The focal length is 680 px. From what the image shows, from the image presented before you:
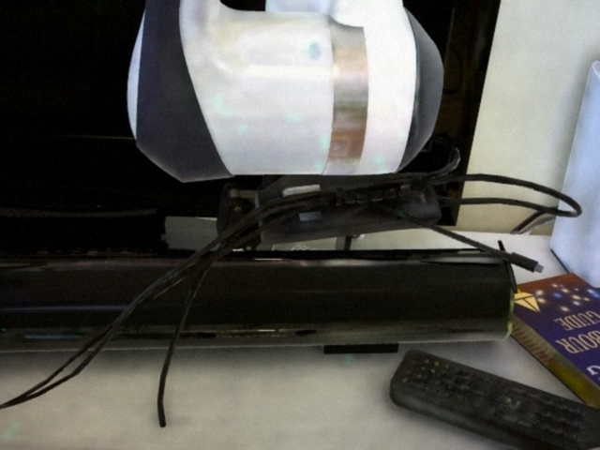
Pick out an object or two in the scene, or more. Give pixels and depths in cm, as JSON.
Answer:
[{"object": "black remote", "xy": [482, 406], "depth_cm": 50.1}]

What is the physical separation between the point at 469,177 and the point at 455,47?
203 millimetres

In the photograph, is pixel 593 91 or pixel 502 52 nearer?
pixel 593 91

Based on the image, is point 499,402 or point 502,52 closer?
point 499,402

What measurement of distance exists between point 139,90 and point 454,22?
0.349m

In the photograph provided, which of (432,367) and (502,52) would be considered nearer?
(432,367)

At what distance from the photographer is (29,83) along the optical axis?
628mm

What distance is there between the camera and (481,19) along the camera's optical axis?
61.0cm

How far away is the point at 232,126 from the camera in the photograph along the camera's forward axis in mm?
368

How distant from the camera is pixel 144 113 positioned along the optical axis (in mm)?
367

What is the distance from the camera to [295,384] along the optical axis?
1.786 ft

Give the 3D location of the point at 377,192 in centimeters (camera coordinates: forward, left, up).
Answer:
(47.5, -5.4, 2.2)

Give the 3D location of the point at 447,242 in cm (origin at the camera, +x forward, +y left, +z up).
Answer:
(76.9, -16.6, -1.9)

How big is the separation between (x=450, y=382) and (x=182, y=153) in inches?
11.11

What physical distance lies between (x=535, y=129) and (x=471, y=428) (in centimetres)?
38.6

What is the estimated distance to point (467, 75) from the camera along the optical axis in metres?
0.635

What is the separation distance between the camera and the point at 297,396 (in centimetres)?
53.3

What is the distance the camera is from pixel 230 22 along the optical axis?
37.1 cm
